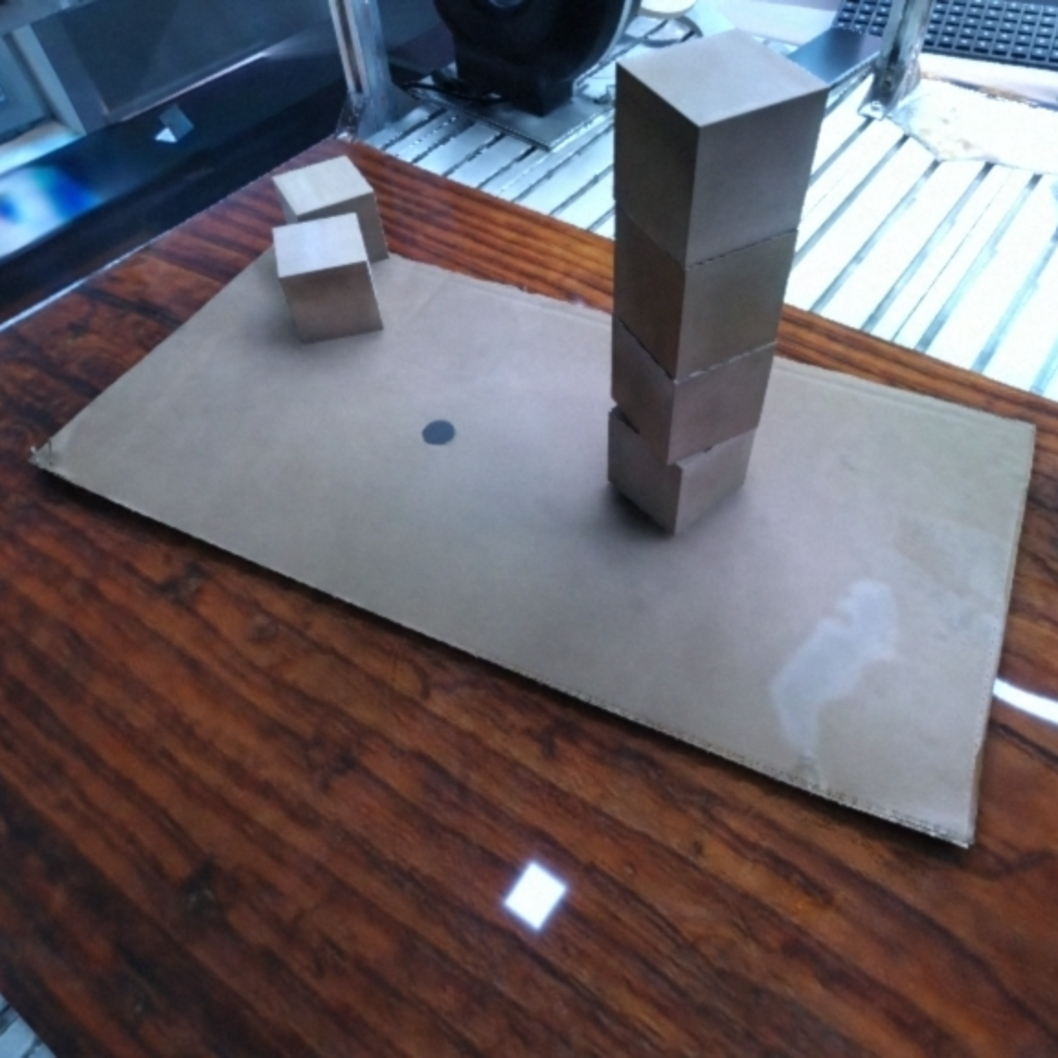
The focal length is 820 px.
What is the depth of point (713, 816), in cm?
38.6
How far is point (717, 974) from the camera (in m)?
0.35
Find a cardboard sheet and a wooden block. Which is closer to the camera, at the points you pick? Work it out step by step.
Cardboard sheet: at (842, 528), depth ~ 47.6 cm
Wooden block: at (315, 287), depth ~ 55.4 cm
Comparison: 47.6 < 55.4
Closer: cardboard sheet
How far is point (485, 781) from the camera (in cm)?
39.9
